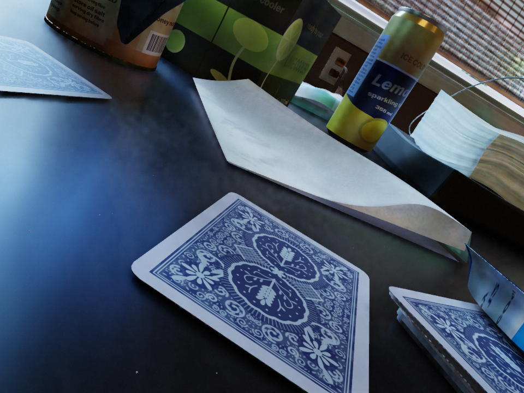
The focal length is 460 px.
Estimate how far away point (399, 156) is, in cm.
49.9
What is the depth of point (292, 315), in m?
0.12
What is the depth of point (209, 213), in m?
0.16
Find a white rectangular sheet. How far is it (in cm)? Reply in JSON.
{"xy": [256, 150], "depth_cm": 26.6}
